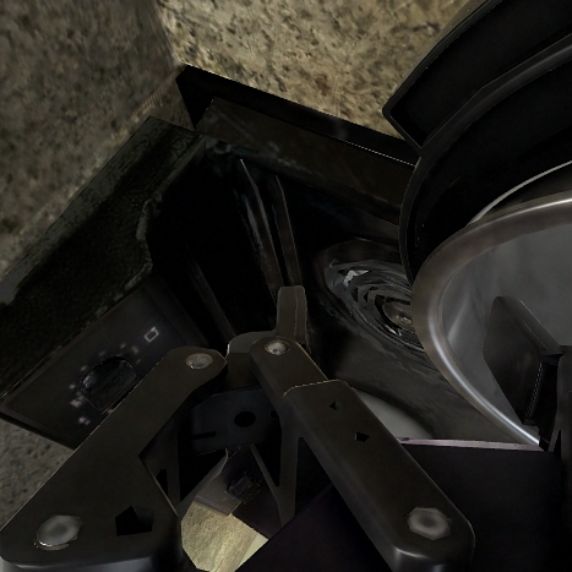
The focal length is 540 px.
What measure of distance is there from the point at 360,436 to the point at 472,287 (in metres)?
0.134

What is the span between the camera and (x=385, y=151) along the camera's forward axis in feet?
1.454

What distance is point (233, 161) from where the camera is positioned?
0.488 meters

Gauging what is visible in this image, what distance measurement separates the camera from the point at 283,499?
0.351 feet

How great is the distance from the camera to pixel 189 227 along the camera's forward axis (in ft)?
1.702

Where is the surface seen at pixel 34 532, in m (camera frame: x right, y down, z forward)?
(-0.033, 0.033, 0.072)

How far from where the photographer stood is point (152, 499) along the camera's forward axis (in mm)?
79

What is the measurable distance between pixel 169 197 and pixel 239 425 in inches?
15.05

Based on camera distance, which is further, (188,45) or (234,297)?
(234,297)

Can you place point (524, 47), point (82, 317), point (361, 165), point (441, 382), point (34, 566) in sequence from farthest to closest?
point (441, 382), point (361, 165), point (82, 317), point (524, 47), point (34, 566)

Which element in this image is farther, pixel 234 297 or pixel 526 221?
pixel 234 297

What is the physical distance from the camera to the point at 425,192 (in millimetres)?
169

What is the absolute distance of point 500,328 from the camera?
6.14 inches

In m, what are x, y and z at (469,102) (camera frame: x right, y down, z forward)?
(0.043, -0.043, 0.127)

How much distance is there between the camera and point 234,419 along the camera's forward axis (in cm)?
11.7

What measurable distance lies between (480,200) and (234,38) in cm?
37.5

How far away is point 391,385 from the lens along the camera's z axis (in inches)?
30.96

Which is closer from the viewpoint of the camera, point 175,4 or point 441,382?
point 175,4

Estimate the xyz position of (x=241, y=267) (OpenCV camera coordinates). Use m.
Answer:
(-0.053, -0.022, 0.654)

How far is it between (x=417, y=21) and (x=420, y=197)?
0.226 m

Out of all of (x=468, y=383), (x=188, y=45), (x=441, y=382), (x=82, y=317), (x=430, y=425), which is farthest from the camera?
(x=430, y=425)

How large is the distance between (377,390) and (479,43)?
0.762 meters
